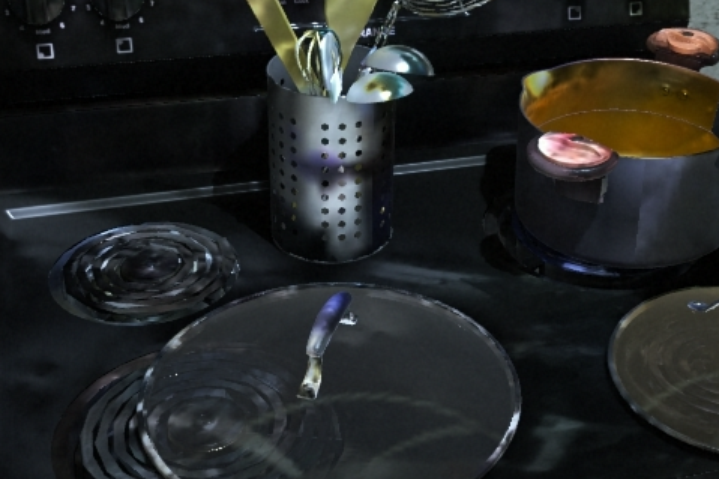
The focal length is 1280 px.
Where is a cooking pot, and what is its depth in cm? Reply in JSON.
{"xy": [647, 129], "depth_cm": 140.5}
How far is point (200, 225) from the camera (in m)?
1.279
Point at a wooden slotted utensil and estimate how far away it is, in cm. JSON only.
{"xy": [347, 5], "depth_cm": 118.7}
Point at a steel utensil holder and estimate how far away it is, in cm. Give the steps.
Location: (320, 244)
Edges: (268, 156), (394, 153)
Size in the image = sqrt((394 - 268)^2 + (156 - 153)^2) = 126 px
Real size: about 11.9 cm
Distance = focal length * real size / size in the image = 1280 * 11.9 / 126 = 120.9 cm
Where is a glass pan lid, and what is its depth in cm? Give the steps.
Location: (302, 388)
Edges: (136, 406), (520, 406)
Size in the image = 520 - 136 = 384 px
Real size: about 30.6 cm
Distance = focal length * real size / size in the image = 1280 * 30.6 / 384 = 102.0 cm
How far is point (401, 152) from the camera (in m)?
1.422
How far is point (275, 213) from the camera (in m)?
1.237
